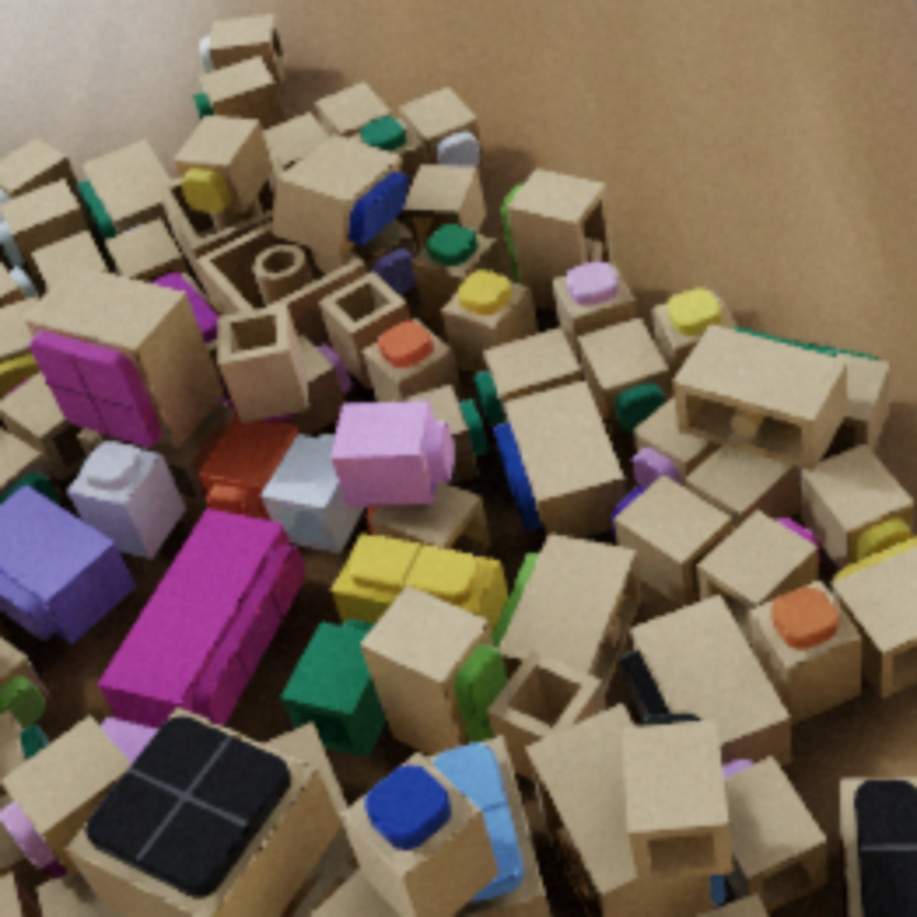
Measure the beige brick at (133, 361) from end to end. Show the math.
Real span ≈ 2.1 cm
Endpoints: (32, 336), (219, 383)
Apparent span = √((219 − 32)² + (383 − 336)²) = 193 px
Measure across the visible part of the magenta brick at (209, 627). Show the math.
Real span ≈ 1.3 cm
Endpoints: (154, 593), (258, 658)
Apparent span = √((258 − 154)² + (658 − 593)²) = 123 px
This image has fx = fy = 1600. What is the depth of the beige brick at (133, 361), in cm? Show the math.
Distance = focal length × real span / apparent span = 1600 × 2.1 / 193 = 17.4 cm
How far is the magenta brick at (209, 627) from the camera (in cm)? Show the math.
Distance = focal length × real span / apparent span = 1600 × 1.3 / 123 = 16.9 cm
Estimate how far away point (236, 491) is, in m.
0.180
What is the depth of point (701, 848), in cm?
13.0
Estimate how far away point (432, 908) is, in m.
0.123
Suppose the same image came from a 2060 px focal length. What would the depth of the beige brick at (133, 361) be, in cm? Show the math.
Distance = focal length × real span / apparent span = 2060 × 2.1 / 193 = 22.4 cm
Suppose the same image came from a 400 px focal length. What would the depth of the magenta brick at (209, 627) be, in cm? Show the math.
Distance = focal length × real span / apparent span = 400 × 1.3 / 123 = 4.2 cm
